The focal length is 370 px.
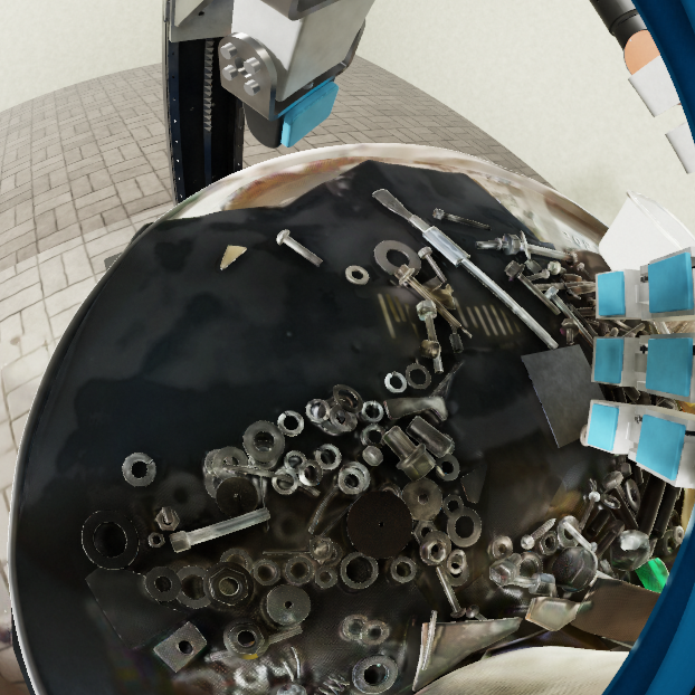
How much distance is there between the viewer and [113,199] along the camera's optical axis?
143.4 cm

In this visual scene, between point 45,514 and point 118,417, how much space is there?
4.8cm

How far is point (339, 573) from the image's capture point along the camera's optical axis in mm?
115

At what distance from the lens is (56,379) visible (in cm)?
11.5

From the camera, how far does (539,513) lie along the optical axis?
14.7cm

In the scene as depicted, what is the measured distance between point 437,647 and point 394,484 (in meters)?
0.07

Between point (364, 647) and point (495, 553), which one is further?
point (495, 553)

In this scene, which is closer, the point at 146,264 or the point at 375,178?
the point at 146,264

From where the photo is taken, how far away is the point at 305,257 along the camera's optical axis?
18.4 cm

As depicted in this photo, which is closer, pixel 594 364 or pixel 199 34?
pixel 594 364

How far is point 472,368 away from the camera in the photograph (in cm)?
18.0

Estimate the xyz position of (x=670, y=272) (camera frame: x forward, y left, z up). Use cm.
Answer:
(10.4, -13.1, 3.0)

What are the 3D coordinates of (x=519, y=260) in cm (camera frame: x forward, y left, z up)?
(23.9, -12.4, 6.2)

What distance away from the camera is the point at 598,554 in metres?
0.13

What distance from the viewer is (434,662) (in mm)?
94

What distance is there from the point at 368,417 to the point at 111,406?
10.3cm

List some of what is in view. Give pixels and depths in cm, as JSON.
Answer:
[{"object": "metal washer", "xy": [367, 659], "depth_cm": 9.6}, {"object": "dark round disc", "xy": [396, 533], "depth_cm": 12.5}, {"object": "flat grey square", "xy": [569, 386], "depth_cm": 18.9}]

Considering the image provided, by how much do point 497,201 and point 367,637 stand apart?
312 mm
